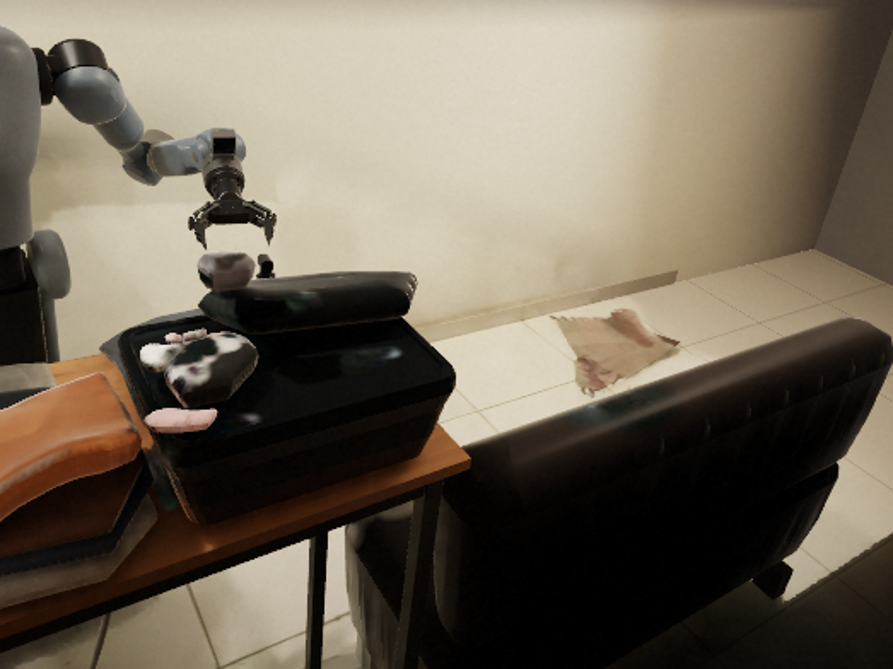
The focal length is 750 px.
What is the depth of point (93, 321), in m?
2.189
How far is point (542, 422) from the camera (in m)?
1.272
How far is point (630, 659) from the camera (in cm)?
181.3
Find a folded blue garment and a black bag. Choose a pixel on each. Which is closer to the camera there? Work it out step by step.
Folded blue garment: at (82, 548), depth ~ 74.0 cm
Black bag: at (253, 316), depth ~ 90.9 cm
Depths: 74.0 < 90.9
Answer: folded blue garment
